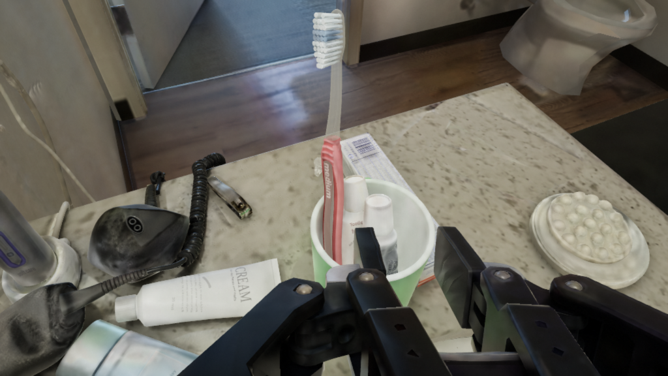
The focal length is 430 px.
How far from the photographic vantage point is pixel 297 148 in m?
0.429

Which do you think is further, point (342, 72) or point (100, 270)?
point (342, 72)

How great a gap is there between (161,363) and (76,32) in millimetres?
1517

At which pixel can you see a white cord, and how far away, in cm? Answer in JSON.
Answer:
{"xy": [76, 180], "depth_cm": 49.0}

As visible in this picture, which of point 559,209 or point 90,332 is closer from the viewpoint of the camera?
point 90,332

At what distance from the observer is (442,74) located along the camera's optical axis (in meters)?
2.006

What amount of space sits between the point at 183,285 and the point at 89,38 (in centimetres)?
147.9

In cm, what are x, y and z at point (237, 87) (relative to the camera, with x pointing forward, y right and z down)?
(189.5, -42.3, -44.3)

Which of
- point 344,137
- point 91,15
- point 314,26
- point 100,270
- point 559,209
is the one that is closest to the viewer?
point 314,26

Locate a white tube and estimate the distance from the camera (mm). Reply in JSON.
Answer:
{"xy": [199, 297], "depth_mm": 295}

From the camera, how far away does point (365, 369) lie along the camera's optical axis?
104 mm

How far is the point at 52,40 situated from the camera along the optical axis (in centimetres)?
100.8

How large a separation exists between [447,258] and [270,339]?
78mm

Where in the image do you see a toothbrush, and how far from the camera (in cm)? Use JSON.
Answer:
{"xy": [331, 41], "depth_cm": 22.1}

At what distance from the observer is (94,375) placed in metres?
0.261

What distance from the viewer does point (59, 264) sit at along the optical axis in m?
0.307

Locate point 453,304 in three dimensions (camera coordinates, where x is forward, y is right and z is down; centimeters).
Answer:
(14.8, 4.1, 4.0)

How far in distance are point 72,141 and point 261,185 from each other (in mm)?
668

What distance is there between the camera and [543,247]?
0.349 metres

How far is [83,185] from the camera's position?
846 millimetres
